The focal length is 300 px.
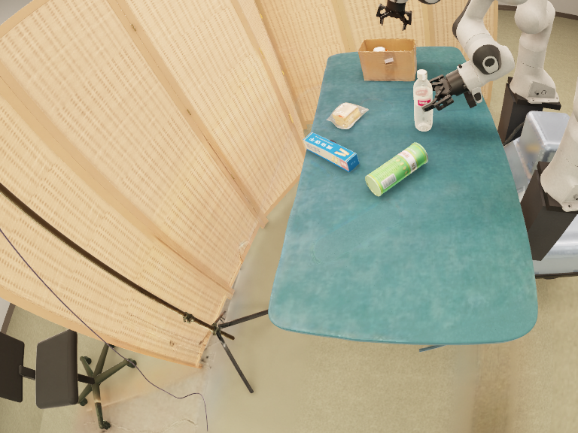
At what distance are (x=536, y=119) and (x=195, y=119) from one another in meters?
1.38

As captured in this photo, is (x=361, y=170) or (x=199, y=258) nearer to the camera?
(x=361, y=170)

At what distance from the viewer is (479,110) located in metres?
0.90

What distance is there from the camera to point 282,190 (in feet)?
6.28

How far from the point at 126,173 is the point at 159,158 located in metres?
0.17

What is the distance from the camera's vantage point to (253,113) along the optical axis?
147.4 cm

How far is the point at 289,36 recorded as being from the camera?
1.68m

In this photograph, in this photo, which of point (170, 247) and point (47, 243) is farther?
point (170, 247)

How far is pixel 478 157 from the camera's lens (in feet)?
2.62

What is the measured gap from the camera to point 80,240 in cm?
85.0

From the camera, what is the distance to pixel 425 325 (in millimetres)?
604

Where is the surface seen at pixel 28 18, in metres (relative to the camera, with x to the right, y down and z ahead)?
(-0.781, -0.594, 0.507)

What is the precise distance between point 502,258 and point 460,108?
60.7 cm

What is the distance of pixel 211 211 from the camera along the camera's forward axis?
4.766 feet

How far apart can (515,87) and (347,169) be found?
787 mm

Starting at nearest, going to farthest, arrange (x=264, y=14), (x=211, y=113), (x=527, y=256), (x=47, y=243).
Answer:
(x=527, y=256) < (x=47, y=243) < (x=211, y=113) < (x=264, y=14)

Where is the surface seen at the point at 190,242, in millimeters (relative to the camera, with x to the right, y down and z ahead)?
(-462, 122, 1354)
